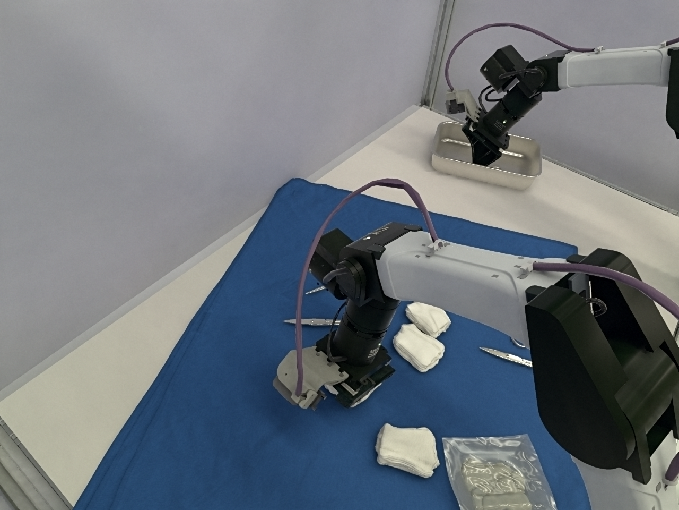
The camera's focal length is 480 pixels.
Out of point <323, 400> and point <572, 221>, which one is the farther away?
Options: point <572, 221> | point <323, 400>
point <572, 221>

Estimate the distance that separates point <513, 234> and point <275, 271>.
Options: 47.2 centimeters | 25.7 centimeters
47.2 centimeters

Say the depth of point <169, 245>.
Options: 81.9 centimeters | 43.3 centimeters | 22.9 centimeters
81.9 centimeters

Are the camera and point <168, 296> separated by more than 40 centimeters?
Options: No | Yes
Yes

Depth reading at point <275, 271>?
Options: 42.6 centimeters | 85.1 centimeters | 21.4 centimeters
85.1 centimeters

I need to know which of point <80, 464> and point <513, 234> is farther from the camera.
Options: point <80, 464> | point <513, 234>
point <513, 234>

